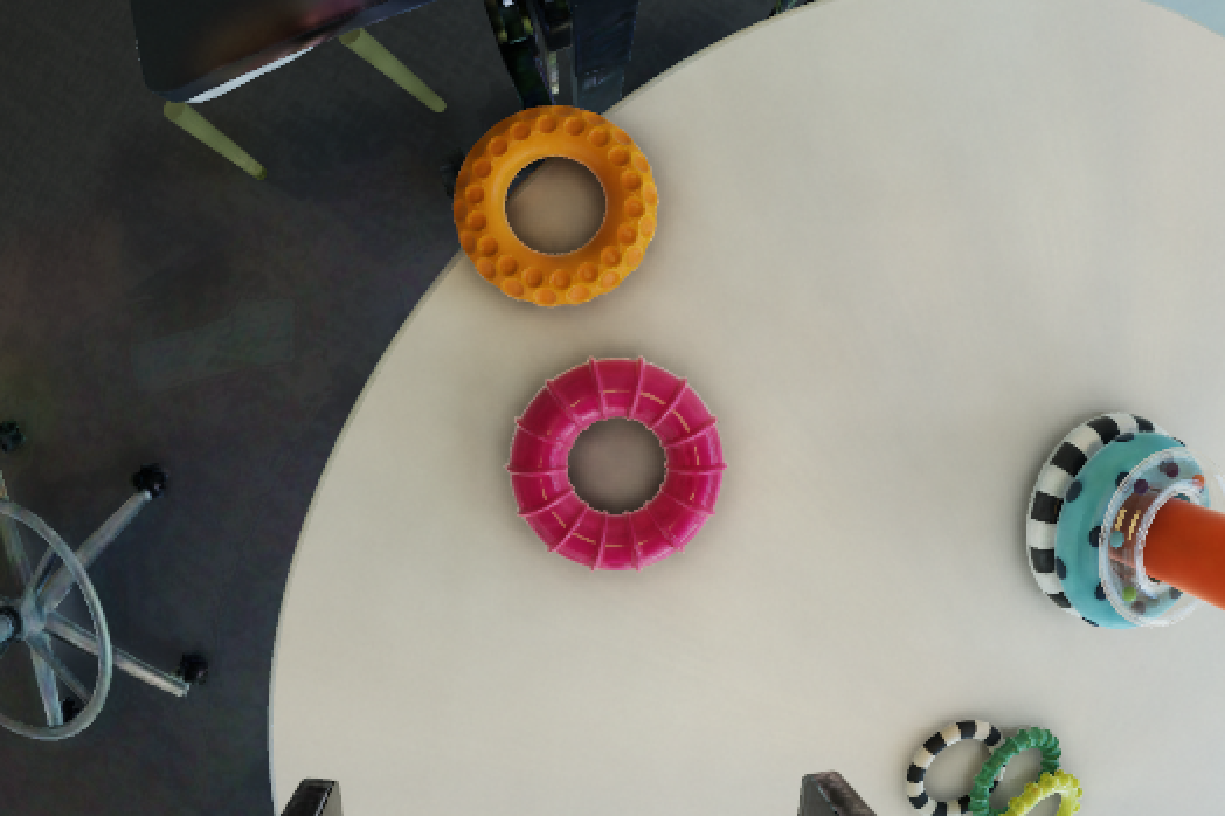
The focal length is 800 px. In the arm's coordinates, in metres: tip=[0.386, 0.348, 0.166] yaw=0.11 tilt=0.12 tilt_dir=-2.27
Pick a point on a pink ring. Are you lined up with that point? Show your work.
Pink ring: at (527, 471)
Going straight down, the gripper lands at: (582, 546)
Offset right in the image ~ -0.024 m
Offset up in the image ~ 0.033 m
Image right, in the arm's axes = (cos(yaw), sin(yaw)) = (cos(0.11), sin(0.11)) = (0.994, 0.110)
Image up, in the arm's axes = (-sin(yaw), cos(yaw)) = (-0.110, 0.994)
Move = offset right * image right + offset up * image up = -0.024 * (0.994, 0.110) + 0.033 * (-0.110, 0.994) = (-0.027, 0.030) m
New position = tip + move = (0.386, 0.348) + (-0.027, 0.030) = (0.359, 0.378) m
Length of the move = sqrt((-0.027)**2 + 0.030**2) = 0.040 m
Lined up (within 0.02 m)? 0.040 >= 0.02, so no
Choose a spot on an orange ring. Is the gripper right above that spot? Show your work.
Orange ring: at (611, 164)
Going straight down, the gripper lands at: (582, 546)
Offset right in the image ~ 0.013 m
Offset up in the image ~ 0.162 m
Image right, in the arm's axes = (cos(yaw), sin(yaw)) = (cos(0.11), sin(0.11)) = (0.994, 0.110)
Image up, in the arm's axes = (-sin(yaw), cos(yaw)) = (-0.110, 0.994)
Move = offset right * image right + offset up * image up = 0.013 * (0.994, 0.110) + 0.162 * (-0.110, 0.994) = (-0.005, 0.162) m
New position = tip + move = (0.386, 0.348) + (-0.005, 0.162) = (0.381, 0.510) m
Length of the move = sqrt((-0.005)**2 + 0.162**2) = 0.162 m
Lined up (within 0.02 m)? 0.162 >= 0.02, so no
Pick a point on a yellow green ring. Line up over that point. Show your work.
Yellow green ring: at (1071, 796)
Going straight down, the gripper lands at: (582, 546)
Offset right in the image ~ 0.283 m
Offset up in the image ~ -0.162 m
Image right, in the arm's axes = (cos(yaw), sin(yaw)) = (cos(0.11), sin(0.11)) = (0.994, 0.110)
Image up, in the arm's axes = (-sin(yaw), cos(yaw)) = (-0.110, 0.994)
Move = offset right * image right + offset up * image up = 0.283 * (0.994, 0.110) + (-0.162) * (-0.110, 0.994) = (0.299, -0.130) m
New position = tip + move = (0.386, 0.348) + (0.299, -0.130) = (0.685, 0.218) m
Length of the move = sqrt(0.299**2 + (-0.130)**2) = 0.326 m
Lined up to begin with (within 0.02 m)? 0.326 >= 0.02, so no
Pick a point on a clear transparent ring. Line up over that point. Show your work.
Clear transparent ring: at (1127, 508)
Going straight down, the gripper lands at: (582, 546)
Offset right in the image ~ 0.238 m
Offset up in the image ~ 0.020 m
Image right, in the arm's axes = (cos(yaw), sin(yaw)) = (cos(0.11), sin(0.11)) = (0.994, 0.110)
Image up, in the arm's axes = (-sin(yaw), cos(yaw)) = (-0.110, 0.994)
Move = offset right * image right + offset up * image up = 0.238 * (0.994, 0.110) + 0.020 * (-0.110, 0.994) = (0.234, 0.046) m
New position = tip + move = (0.386, 0.348) + (0.234, 0.046) = (0.620, 0.394) m
Length of the move = sqrt(0.234**2 + 0.046**2) = 0.238 m
Lined up to begin with (within 0.02 m)? 0.238 >= 0.02, so no
